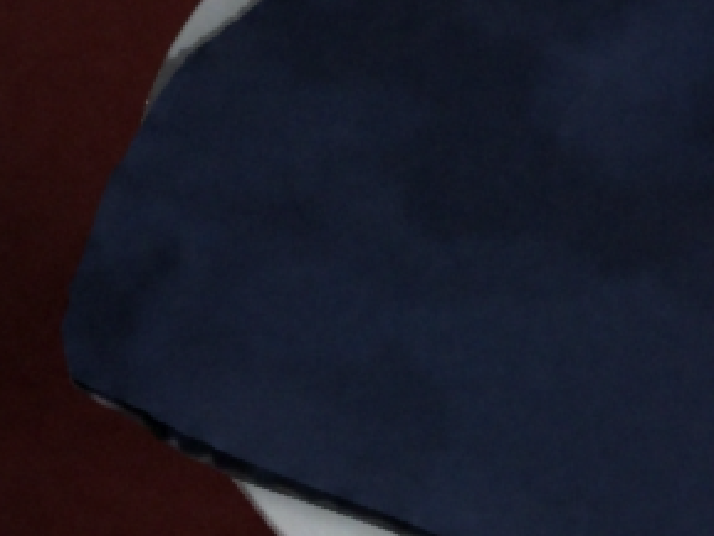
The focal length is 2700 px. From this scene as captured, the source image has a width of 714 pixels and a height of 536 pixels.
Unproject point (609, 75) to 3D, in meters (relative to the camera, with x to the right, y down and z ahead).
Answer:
(0.126, -0.096, 1.346)

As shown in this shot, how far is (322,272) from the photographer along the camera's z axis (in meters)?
1.212

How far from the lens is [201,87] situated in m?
1.296

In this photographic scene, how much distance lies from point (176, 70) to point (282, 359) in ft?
0.701

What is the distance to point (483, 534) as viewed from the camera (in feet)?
3.601

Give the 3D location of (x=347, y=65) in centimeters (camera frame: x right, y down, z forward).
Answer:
(-0.5, -10.0, 132.6)

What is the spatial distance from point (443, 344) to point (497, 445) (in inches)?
2.53

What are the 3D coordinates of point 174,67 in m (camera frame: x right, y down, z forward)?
(-0.090, -0.098, 1.323)

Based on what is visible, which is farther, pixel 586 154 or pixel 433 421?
pixel 586 154

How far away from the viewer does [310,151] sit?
1277mm

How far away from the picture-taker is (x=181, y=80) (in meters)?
1.298

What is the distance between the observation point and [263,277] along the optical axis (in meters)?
1.203

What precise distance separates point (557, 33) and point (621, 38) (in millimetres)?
33

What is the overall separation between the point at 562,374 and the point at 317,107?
205 mm

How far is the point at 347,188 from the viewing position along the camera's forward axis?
1259mm

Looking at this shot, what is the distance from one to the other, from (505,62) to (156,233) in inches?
8.73

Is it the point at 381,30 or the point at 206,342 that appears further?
the point at 381,30

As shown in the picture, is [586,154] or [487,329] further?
[586,154]

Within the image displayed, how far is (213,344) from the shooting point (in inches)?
46.02

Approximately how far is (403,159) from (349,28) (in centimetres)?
10.1

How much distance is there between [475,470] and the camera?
112.8cm
